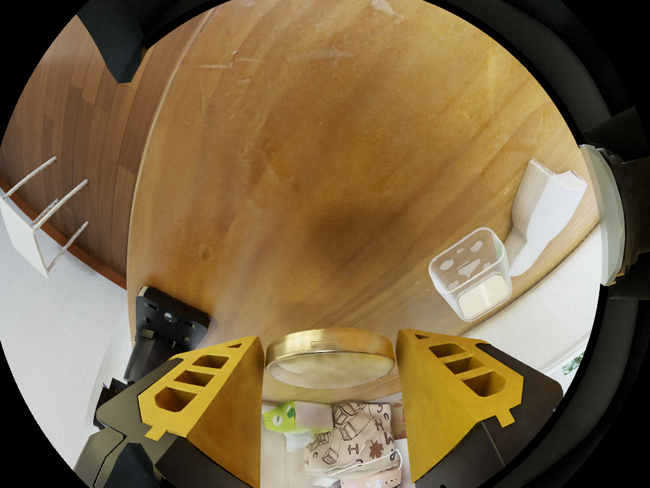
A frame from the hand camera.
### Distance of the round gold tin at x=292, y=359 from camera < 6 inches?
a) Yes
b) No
a

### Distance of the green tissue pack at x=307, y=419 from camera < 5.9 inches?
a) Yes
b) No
b

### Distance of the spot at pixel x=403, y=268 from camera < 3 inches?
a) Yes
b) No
b

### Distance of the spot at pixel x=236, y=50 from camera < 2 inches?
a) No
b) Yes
a

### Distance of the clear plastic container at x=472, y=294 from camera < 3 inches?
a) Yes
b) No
b

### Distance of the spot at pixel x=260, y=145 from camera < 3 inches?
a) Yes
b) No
b

